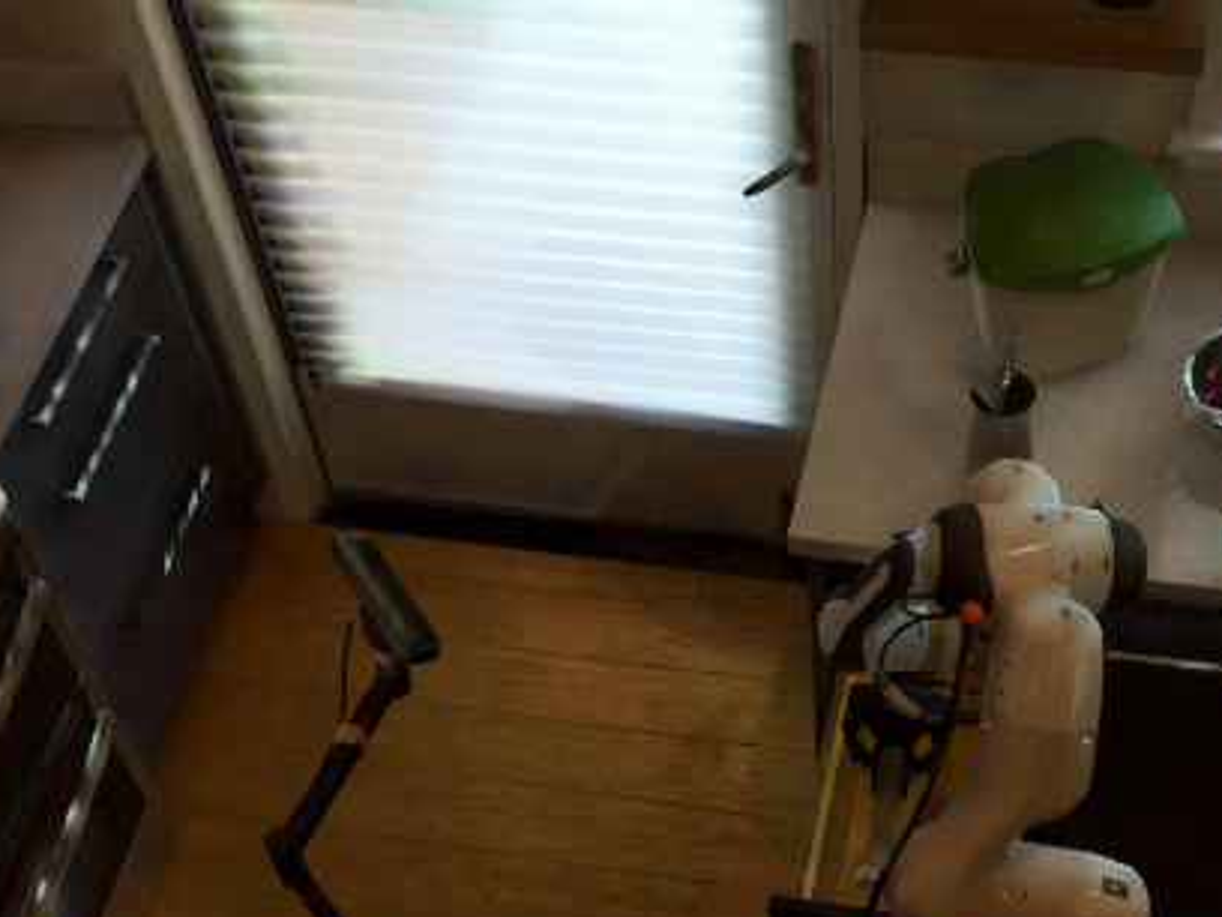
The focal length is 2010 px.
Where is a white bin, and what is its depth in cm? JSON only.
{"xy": [1067, 250], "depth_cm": 246.6}
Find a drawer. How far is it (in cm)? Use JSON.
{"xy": [166, 388], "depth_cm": 323.3}
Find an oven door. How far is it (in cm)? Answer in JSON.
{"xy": [82, 891], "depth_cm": 296.1}
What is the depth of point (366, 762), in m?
3.424
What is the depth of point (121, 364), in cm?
306.9
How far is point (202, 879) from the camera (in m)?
3.297
